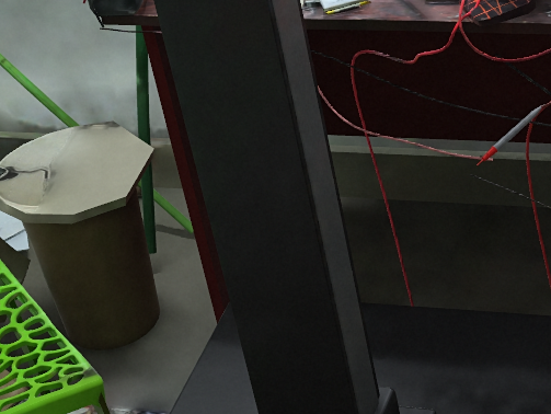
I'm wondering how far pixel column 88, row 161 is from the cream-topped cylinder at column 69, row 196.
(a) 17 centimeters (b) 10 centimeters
b
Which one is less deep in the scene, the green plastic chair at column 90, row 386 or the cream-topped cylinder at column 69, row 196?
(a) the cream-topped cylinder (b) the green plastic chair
b
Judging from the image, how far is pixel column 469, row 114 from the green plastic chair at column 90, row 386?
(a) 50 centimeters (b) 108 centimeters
b
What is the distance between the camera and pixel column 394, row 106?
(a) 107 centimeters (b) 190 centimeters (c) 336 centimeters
c
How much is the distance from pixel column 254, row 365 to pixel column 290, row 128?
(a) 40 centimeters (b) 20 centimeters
a
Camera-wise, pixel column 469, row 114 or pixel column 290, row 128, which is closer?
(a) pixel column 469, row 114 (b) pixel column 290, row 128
b
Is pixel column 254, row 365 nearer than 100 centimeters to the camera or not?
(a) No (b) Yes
a
